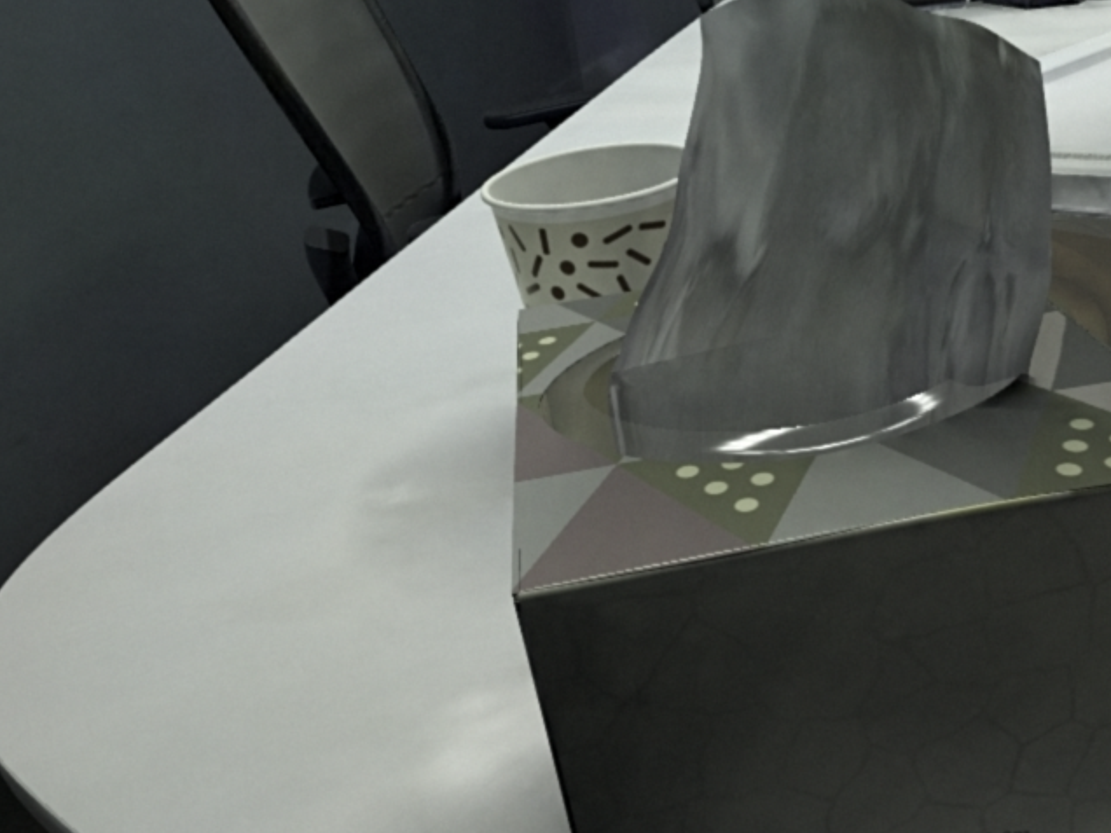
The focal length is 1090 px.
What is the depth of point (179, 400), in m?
1.93
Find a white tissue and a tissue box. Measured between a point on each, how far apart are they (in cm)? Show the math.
White tissue: pixel (891, 208), depth: about 18.1 cm
Tissue box: pixel (774, 811), depth: about 17.8 cm
Gap across the image: about 10.1 cm
Depth gap = 18.1 - 17.8 = 0.3 cm
Total distance = sqrt(gap across the image^2 + depth gap^2) = sqrt(10.1^2 + 0.3^2) = 10.1 cm
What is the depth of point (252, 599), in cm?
39.1
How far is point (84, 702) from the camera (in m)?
0.35
